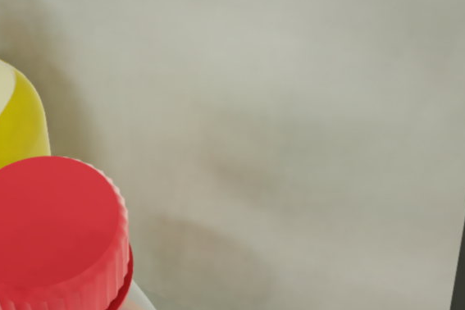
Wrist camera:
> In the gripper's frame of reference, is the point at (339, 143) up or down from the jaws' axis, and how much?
down 2.4 cm
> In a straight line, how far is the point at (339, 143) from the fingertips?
14.2 cm
